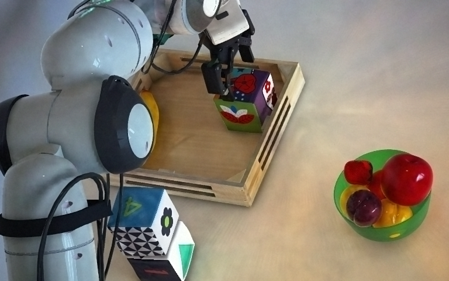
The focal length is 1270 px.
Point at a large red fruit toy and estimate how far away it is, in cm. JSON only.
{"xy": [412, 176], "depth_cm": 189.3}
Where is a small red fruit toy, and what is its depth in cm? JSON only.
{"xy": [363, 178], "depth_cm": 196.6}
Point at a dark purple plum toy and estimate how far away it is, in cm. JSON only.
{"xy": [362, 204], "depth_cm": 189.4}
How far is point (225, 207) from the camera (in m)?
2.13
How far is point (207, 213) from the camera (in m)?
2.13
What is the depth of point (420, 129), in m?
2.12
